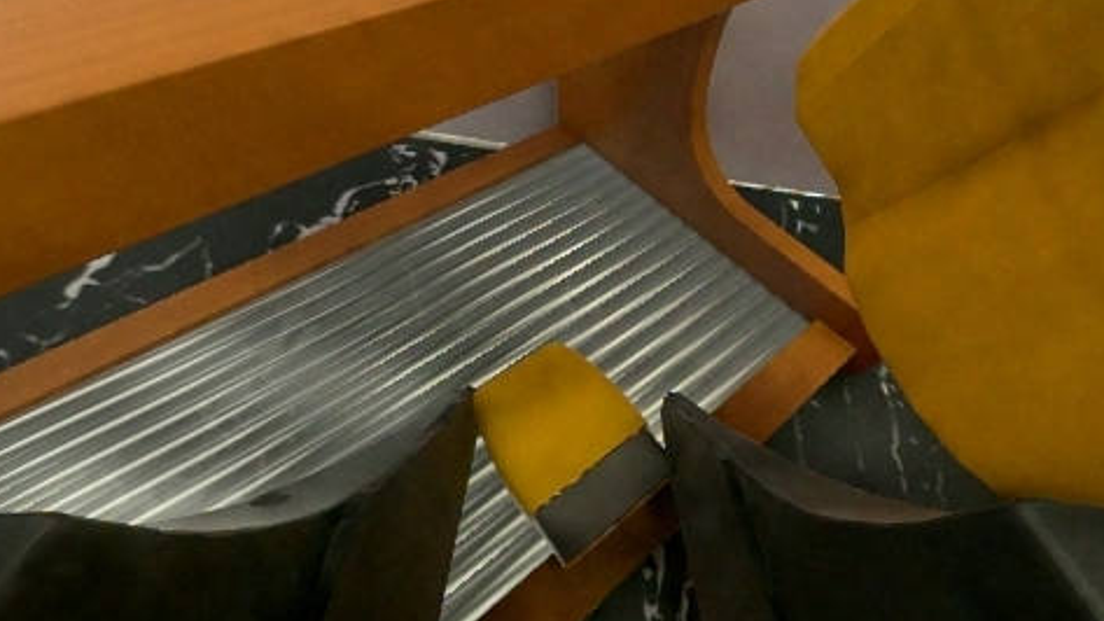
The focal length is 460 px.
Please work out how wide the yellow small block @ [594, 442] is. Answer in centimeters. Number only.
4.2
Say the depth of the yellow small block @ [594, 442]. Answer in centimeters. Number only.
12.8
